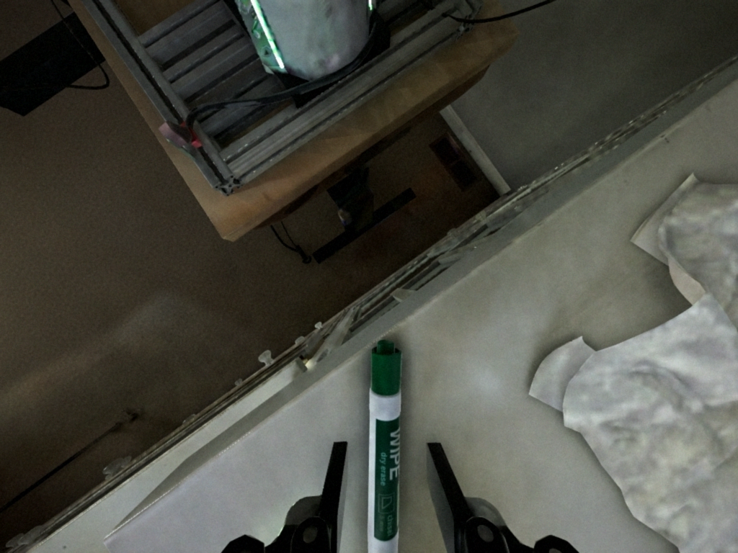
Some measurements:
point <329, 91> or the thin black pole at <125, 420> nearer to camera point <329, 91>
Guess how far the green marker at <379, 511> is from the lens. about 11.7 cm
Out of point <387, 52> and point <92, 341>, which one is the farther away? point <92, 341>
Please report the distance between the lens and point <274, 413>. about 13.7 cm
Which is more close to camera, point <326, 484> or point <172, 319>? point <326, 484>
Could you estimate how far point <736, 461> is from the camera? about 12.7 cm
